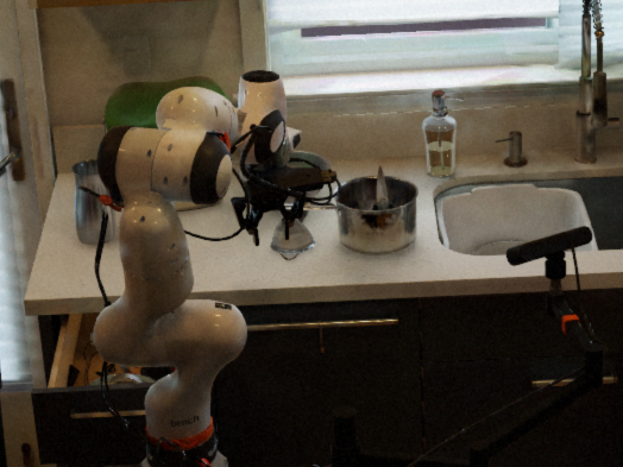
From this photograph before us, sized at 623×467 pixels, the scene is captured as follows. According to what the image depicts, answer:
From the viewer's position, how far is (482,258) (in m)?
4.183

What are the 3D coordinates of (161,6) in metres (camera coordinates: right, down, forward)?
(-0.326, -0.493, 4.539)

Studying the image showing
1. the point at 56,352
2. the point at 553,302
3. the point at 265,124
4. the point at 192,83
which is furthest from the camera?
the point at 192,83

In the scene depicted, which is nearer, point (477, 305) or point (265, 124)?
point (265, 124)

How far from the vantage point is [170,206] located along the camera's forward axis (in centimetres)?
329.4

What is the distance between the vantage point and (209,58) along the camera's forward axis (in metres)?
4.591

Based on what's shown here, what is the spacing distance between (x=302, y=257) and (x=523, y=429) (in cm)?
124.3

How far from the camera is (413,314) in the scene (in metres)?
4.152

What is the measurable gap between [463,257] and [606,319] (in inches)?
12.20

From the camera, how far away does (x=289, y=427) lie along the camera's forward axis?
4261 millimetres

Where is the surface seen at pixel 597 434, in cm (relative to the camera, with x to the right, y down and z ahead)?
(58.3, 41.0, 427.2)

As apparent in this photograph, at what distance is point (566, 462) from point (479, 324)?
0.371m

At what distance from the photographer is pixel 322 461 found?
429.6 cm

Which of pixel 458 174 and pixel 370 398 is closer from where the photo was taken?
pixel 370 398

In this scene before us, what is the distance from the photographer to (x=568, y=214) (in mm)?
4539

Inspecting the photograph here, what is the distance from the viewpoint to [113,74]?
460.5cm

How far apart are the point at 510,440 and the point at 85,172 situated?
5.118 ft
